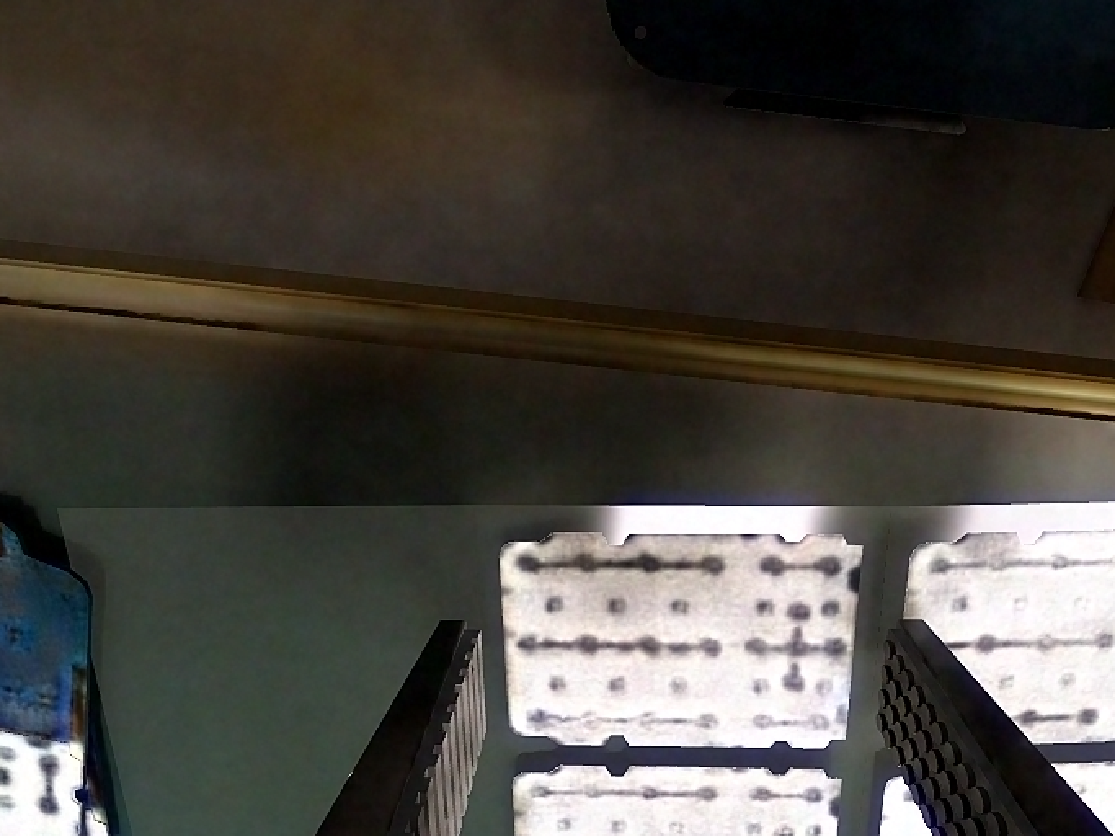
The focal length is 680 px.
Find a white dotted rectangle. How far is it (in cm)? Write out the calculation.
Pixel: (697, 632)
Opposite edges: (504, 638), (853, 641)
Apparent size = √((853 - 504)² + (641 - 638)²) = 349 px
Actual size ≈ 6.9 cm
Distance = focal length · actual size / apparent size = 680 · 6.9 / 349 = 13.4 cm
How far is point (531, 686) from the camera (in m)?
0.139
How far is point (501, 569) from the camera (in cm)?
13.3
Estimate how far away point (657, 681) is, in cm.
13.8
